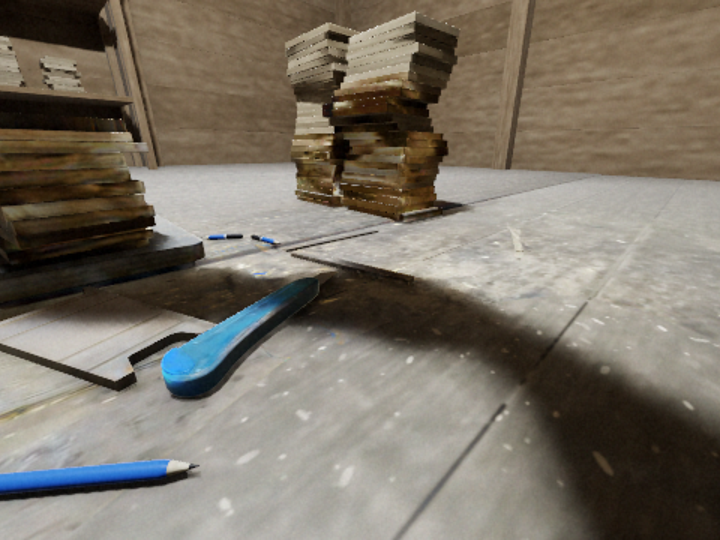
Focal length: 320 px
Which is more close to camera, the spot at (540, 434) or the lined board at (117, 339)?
The spot at (540, 434).

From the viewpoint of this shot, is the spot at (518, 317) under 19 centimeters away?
No.

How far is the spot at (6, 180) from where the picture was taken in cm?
29.7 centimeters.

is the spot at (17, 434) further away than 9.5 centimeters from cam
Yes.

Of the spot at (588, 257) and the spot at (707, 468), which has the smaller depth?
The spot at (707, 468).

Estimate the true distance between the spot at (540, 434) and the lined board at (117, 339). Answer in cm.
27.4 centimeters.

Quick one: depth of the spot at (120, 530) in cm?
12.6 centimeters.

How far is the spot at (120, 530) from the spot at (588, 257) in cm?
50.5 centimeters.

